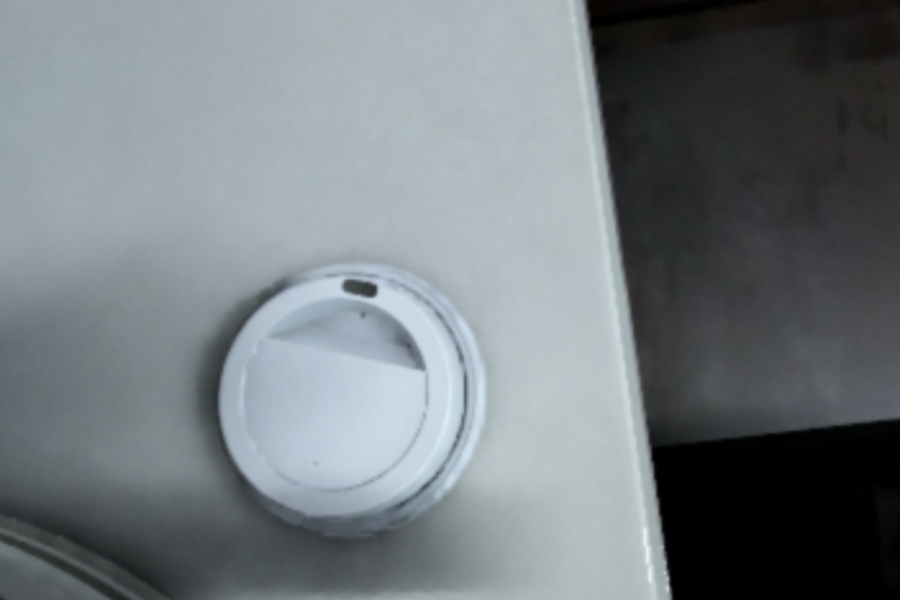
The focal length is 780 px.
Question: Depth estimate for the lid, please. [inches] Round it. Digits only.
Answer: 10

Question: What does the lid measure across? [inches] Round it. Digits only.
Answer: 3

